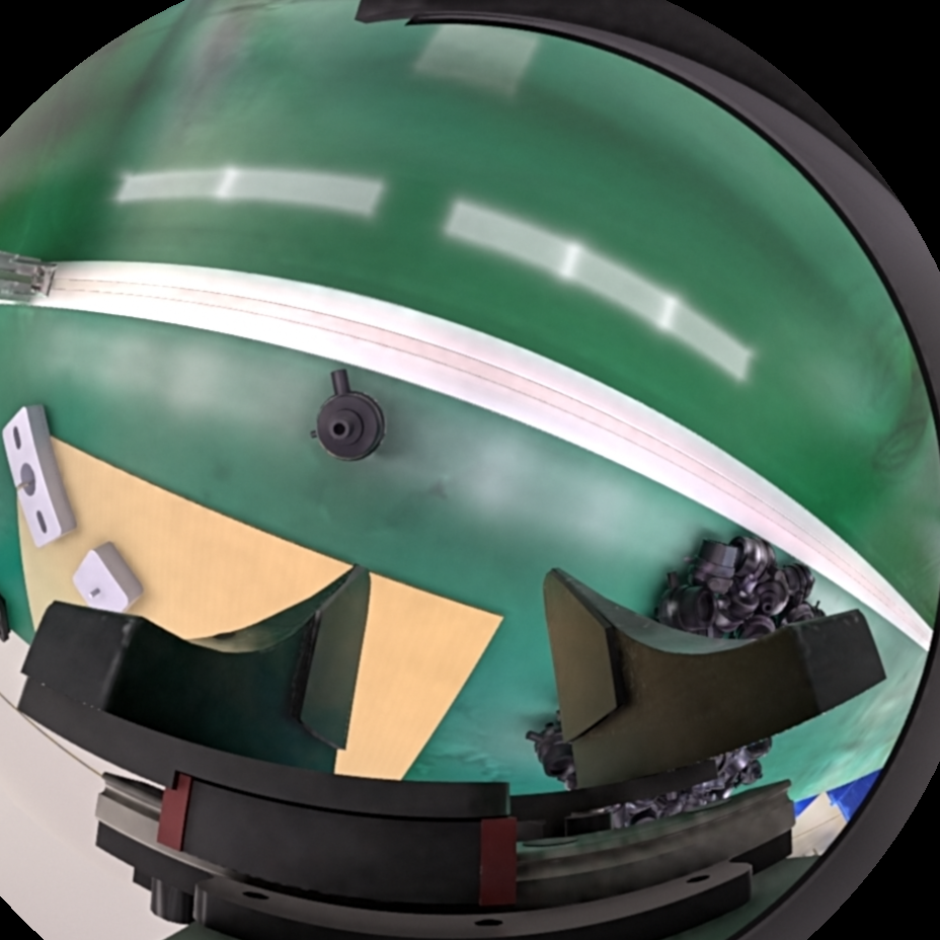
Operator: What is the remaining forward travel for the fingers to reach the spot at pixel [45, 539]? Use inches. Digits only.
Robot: 1.5
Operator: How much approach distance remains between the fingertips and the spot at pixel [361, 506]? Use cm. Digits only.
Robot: 7.4
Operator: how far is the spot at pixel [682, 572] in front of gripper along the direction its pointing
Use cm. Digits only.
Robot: 5.3
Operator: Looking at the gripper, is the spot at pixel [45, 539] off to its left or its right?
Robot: left
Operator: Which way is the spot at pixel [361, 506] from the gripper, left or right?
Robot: left
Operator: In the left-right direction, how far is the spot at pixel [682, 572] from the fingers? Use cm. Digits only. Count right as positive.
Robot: 17.0
